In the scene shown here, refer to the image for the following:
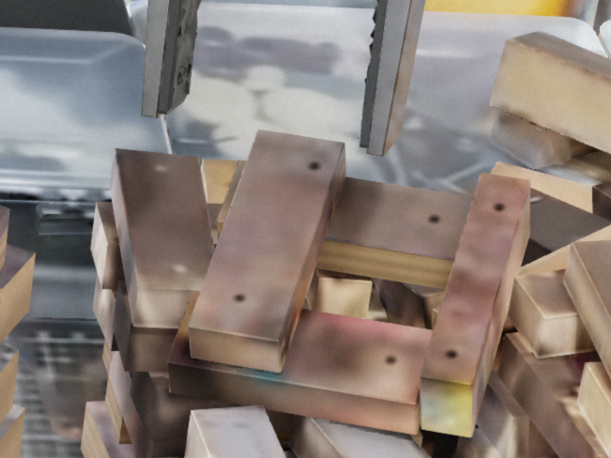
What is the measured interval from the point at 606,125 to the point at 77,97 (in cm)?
15.2

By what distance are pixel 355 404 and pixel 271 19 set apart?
297 millimetres

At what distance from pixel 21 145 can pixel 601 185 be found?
0.540ft

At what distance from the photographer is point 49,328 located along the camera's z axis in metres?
1.114

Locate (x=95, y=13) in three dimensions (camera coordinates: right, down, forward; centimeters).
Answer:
(-6.3, -6.5, 119.8)

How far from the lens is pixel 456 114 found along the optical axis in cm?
118.7

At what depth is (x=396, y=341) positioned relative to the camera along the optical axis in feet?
3.142

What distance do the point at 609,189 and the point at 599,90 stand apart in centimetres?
7.7

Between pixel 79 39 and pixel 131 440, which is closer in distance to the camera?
pixel 131 440

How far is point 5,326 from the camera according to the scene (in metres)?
0.973

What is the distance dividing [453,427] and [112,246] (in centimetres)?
11.3

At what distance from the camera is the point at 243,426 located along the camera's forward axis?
0.949 meters

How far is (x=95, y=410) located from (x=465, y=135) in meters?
0.178

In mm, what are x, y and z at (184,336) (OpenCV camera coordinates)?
(-29, 26, 961)

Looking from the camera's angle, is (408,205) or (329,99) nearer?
(408,205)

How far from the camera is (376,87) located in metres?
0.937

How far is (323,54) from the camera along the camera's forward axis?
1.210m

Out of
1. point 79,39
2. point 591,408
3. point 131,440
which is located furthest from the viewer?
point 79,39

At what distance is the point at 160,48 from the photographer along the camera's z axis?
3.102 feet

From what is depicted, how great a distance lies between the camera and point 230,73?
1.191 metres

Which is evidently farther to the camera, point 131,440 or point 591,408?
point 131,440

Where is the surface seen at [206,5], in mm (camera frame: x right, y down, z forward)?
(-30, -69, 1229)

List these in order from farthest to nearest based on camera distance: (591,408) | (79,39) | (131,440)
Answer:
(79,39), (131,440), (591,408)
